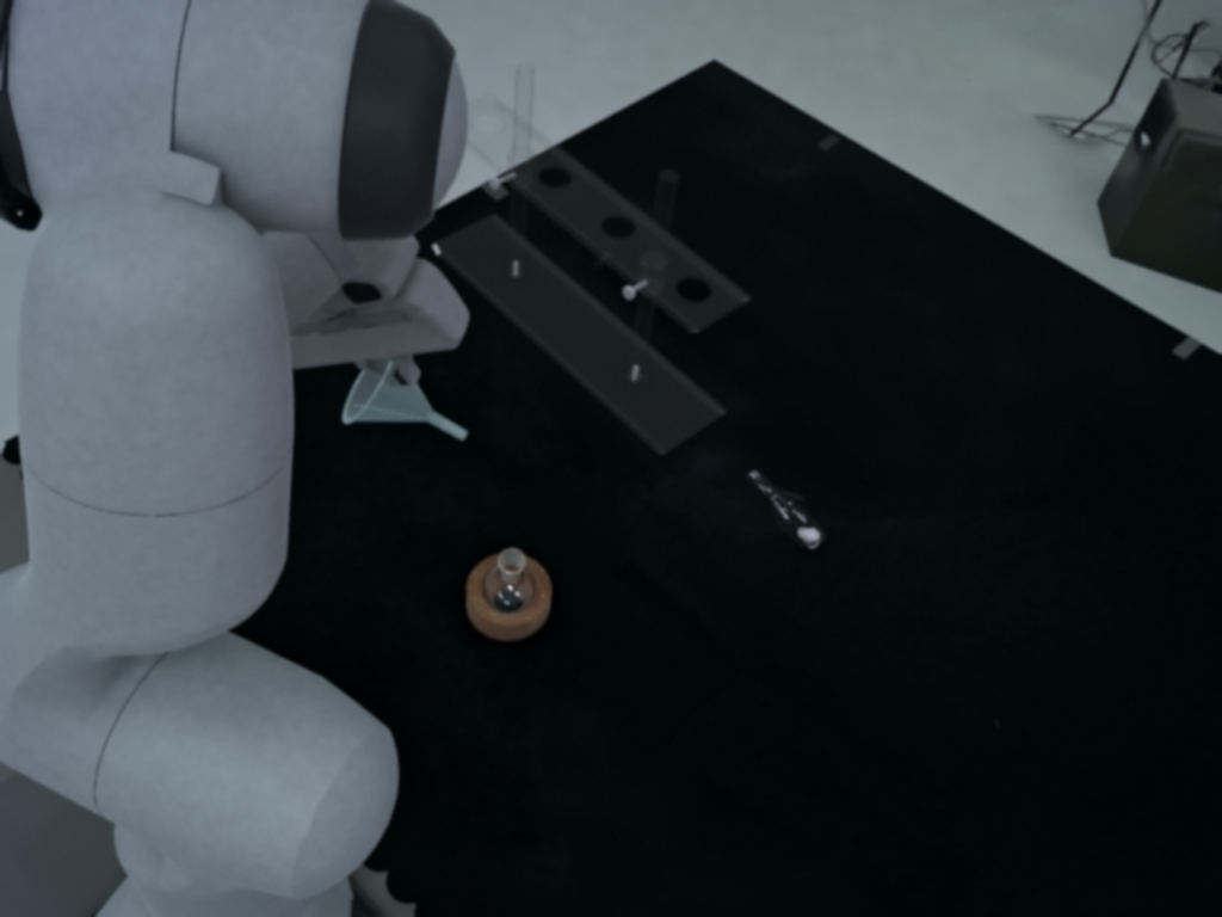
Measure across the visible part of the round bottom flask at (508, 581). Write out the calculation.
Real size ≈ 4.8 cm
Endpoints: (490, 569), (533, 598)
Size in pixels = √((533 - 490)² + (598 - 569)²) = 52 px
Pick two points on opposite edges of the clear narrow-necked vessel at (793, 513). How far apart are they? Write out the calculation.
Real size ≈ 10.1 cm
Endpoints: (751, 471), (822, 541)
Size in pixels = √((822 - 751)² + (541 - 471)²) = 100 px
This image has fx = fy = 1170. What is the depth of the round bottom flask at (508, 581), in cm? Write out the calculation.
Depth = focal length · real size / size in pixels = 1170 · 4.8 / 52 = 108.0 cm
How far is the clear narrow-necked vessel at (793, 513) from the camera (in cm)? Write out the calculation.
Depth = focal length · real size / size in pixels = 1170 · 10.1 / 100 = 118.2 cm
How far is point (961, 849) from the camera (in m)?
1.009
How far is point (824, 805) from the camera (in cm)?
102.2
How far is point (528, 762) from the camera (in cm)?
102.0
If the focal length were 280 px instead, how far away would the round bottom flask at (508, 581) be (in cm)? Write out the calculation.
Depth = focal length · real size / size in pixels = 280 · 4.8 / 52 = 25.8 cm
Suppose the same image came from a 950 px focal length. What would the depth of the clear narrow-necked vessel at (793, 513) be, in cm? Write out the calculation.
Depth = focal length · real size / size in pixels = 950 · 10.1 / 100 = 96.0 cm
